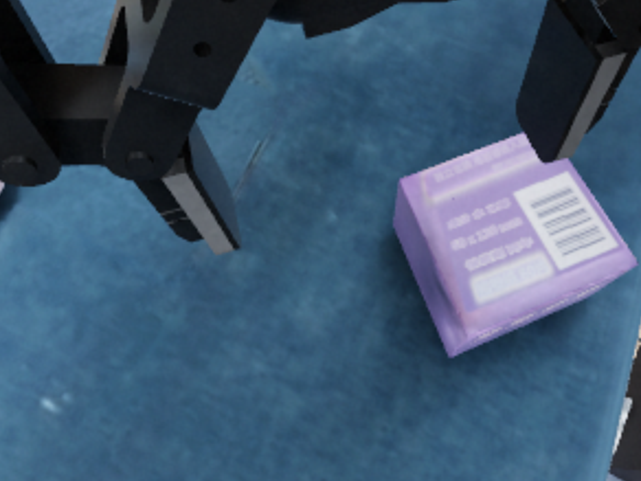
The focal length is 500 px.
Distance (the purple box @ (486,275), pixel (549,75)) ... 8.0 cm
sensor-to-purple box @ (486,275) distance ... 17.9 cm
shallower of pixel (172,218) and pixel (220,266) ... pixel (172,218)
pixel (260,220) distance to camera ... 24.5 cm
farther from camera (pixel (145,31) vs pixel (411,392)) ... pixel (411,392)
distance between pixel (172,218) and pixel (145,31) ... 5.3 cm
